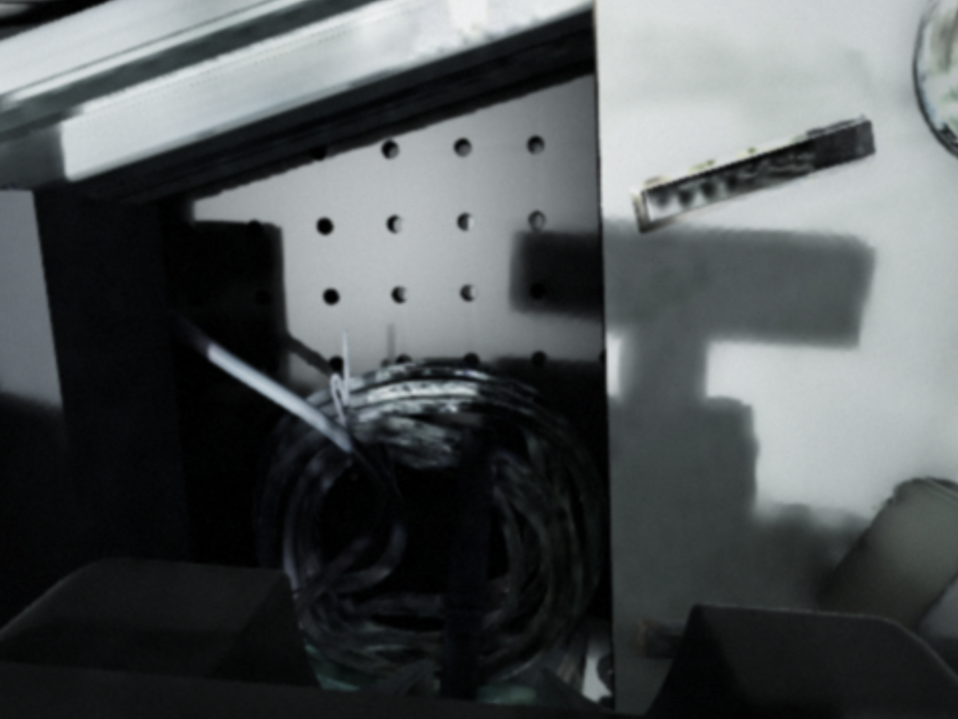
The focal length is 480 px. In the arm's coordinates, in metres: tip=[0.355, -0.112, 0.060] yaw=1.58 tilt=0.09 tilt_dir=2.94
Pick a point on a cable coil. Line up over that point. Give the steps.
Cable coil: at (378, 432)
Where the gripper would land: (491, 544)
Error right in the picture ≈ -0.042 m
Error up in the picture ≈ 0.051 m
Picture right, in the arm's axes = (cos(yaw), sin(yaw)) = (cos(1.58), sin(1.58)) = (-0.009, 1.000)
Picture up, in the arm's axes = (-sin(yaw), cos(yaw)) = (-1.000, -0.009)
Move = error right × picture right + error up × picture up = -0.042 × (-0.009, 1.000) + 0.051 × (-1.000, -0.009) = (-0.051, -0.042) m
Goal = tip + move = (0.355, -0.112) + (-0.051, -0.042) = (0.304, -0.154) m
Distance to move = √((-0.051)² + (-0.042)²) = 0.066 m
Lined up before the move (within 0.02 m)? 0.066 ≥ 0.02, so no
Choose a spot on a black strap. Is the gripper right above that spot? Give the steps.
Black strap: at (460, 665)
Where the gripper would land: (491, 544)
Error right in the picture ≈ -0.007 m
Error up in the picture ≈ -0.020 m
Picture right, in the arm's axes = (cos(yaw), sin(yaw)) = (cos(1.58), sin(1.58)) = (-0.009, 1.000)
Picture up, in the arm's axes = (-sin(yaw), cos(yaw)) = (-1.000, -0.009)
Move = error right × picture right + error up × picture up = -0.007 × (-0.009, 1.000) + (-0.020) × (-1.000, -0.009) = (0.020, -0.007) m
Goal = tip + move = (0.355, -0.112) + (0.020, -0.007) = (0.375, -0.119) m
Distance to move = √(0.020² + (-0.007)²) = 0.021 m
Lined up (within 0.02 m)? 0.021 ≥ 0.02, so no
